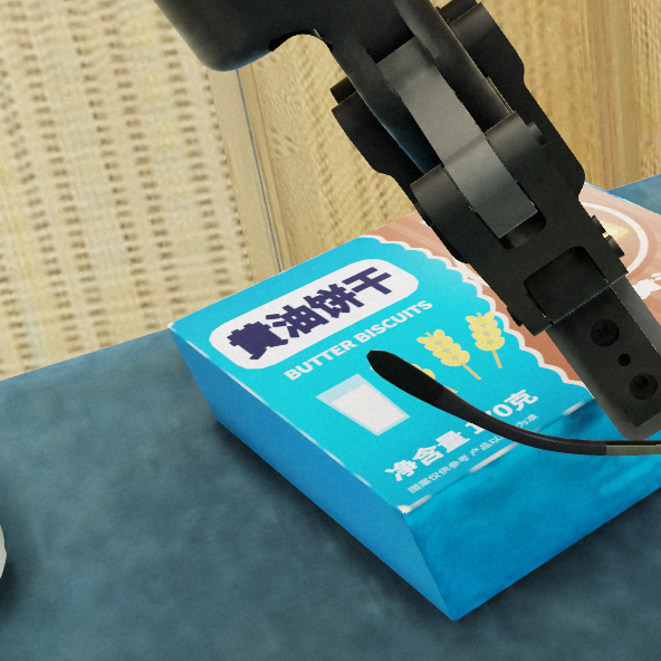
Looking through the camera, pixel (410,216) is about 52.5 centimetres away.
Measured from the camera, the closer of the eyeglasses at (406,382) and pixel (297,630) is the eyeglasses at (406,382).
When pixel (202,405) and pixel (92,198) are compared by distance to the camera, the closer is pixel (202,405).
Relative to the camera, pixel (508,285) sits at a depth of 28.0 centimetres.
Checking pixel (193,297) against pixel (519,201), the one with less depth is pixel (519,201).
